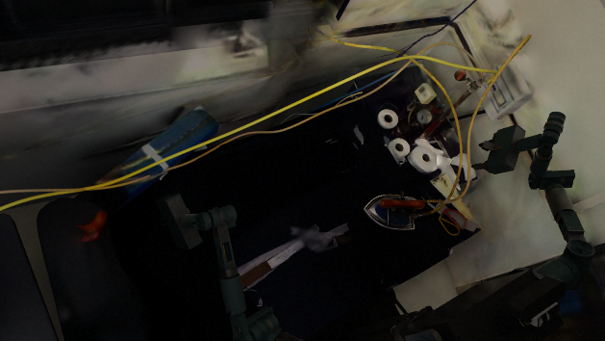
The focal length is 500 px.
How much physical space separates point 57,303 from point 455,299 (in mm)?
1148

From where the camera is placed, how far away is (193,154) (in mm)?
1829

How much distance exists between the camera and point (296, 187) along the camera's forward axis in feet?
6.107

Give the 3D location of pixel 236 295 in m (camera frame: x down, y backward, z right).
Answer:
(0.318, -1.284, -0.170)

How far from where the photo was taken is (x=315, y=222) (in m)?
1.863

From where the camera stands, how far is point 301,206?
73.67 inches

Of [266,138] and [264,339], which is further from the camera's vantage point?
[266,138]

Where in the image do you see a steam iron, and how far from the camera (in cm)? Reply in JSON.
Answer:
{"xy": [391, 210], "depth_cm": 192.4}

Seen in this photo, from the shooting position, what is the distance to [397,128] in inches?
85.53

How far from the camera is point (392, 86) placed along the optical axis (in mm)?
2263

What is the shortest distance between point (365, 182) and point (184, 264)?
0.786 meters

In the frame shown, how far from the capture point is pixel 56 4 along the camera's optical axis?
163.5 centimetres

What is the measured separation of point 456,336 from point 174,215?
30.97 inches

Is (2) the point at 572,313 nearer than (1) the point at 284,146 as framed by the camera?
No

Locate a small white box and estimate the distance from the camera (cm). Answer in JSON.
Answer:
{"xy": [429, 92], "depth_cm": 201.8}

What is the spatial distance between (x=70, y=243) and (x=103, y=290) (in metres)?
0.168

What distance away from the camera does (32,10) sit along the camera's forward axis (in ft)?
5.329

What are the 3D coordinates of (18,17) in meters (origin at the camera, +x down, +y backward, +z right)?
(-0.496, -1.636, -0.923)

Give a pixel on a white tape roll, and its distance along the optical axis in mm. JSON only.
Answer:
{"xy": [406, 149], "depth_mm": 2114}

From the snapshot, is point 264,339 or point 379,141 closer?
point 264,339
